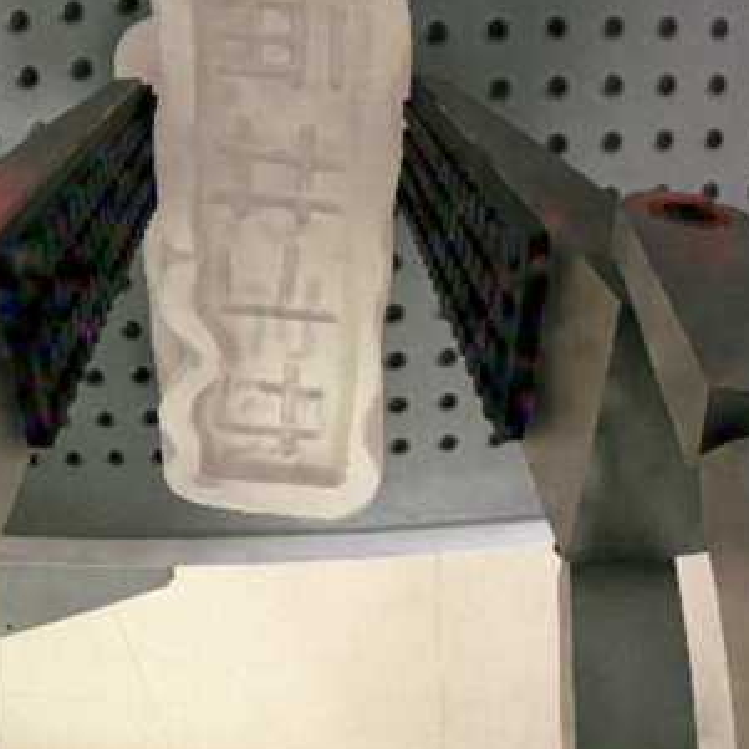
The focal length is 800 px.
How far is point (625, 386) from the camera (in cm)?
4.9
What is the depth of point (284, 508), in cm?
14.9
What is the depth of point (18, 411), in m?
0.066
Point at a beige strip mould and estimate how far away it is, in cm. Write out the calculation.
Location: (309, 158)
Endpoints: (159, 223), (393, 223)
Apparent size = 393 − 159 = 234 px
True size ≈ 3.7 cm
Distance from the camera = focal length × true size / apparent size = 800 × 3.7 / 234 = 12.6 cm
